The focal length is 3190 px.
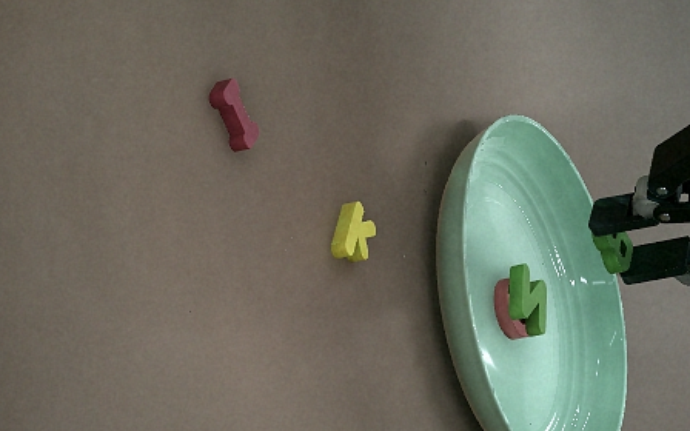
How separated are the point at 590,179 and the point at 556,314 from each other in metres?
0.123

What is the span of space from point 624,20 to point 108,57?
24.86 inches

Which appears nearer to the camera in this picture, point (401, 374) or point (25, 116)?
point (25, 116)

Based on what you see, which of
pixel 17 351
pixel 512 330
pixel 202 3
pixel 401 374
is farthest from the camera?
pixel 512 330

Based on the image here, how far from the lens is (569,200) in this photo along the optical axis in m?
1.757

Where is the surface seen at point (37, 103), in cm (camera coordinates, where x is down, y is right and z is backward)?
(-4.6, -12.7, -132.0)

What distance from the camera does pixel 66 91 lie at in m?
1.342

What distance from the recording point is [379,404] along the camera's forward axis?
1549 millimetres

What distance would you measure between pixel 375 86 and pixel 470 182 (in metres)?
0.101

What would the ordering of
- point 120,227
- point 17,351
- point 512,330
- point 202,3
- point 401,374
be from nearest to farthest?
point 17,351
point 120,227
point 202,3
point 401,374
point 512,330

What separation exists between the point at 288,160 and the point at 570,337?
0.997ft

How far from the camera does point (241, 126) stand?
1459 mm

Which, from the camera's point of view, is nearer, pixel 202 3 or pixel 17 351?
pixel 17 351

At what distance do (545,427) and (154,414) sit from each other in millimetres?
404

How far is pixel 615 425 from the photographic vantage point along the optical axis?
5.689ft

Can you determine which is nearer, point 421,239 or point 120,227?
point 120,227

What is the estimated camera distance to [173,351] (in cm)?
138.0

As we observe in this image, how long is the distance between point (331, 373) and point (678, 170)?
21.4 centimetres

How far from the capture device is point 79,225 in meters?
1.331

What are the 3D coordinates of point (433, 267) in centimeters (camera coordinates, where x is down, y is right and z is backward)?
(2.6, 4.5, -163.4)

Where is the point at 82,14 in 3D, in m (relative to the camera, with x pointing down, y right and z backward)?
(-0.086, -0.113, -1.366)

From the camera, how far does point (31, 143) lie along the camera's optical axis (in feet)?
4.296

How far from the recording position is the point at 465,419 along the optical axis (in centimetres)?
163.4
